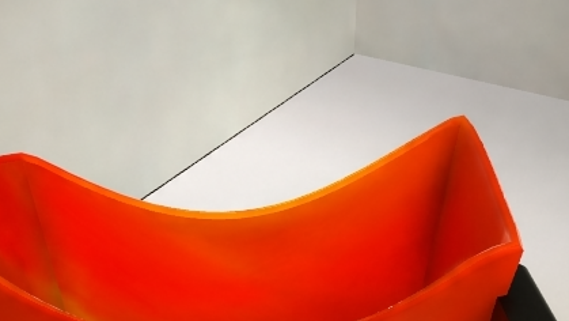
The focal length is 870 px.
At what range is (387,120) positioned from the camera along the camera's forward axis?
326 millimetres

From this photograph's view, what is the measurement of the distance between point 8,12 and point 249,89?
0.119 meters

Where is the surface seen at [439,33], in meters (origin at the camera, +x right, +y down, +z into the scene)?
(0.063, -0.052, 0.360)

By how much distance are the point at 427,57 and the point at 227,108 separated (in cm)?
10.3

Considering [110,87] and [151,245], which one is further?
[110,87]

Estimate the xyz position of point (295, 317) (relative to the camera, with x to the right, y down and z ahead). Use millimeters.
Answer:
(2, 27, 151)

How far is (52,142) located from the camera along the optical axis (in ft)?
0.765

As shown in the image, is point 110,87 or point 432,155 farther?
point 110,87

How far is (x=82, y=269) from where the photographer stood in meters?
0.147

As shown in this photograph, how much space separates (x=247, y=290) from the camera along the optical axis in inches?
5.78

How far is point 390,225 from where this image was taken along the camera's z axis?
0.472 ft

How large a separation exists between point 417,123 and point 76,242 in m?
0.201

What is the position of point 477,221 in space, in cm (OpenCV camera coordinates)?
(2.8, 0.9, 12.5)

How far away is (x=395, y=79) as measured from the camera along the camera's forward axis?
0.360 metres

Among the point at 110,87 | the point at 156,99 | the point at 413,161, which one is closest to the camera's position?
the point at 413,161

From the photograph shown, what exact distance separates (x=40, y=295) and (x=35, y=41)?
9.5 cm

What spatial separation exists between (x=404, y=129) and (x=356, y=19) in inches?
3.04

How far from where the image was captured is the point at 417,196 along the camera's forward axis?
0.142m

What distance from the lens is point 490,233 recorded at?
118mm

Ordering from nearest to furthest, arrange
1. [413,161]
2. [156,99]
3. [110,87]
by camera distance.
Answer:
[413,161] < [110,87] < [156,99]

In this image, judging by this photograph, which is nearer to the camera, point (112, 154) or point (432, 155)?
point (432, 155)

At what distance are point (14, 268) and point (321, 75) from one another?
9.50 inches

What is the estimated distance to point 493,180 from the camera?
121 millimetres
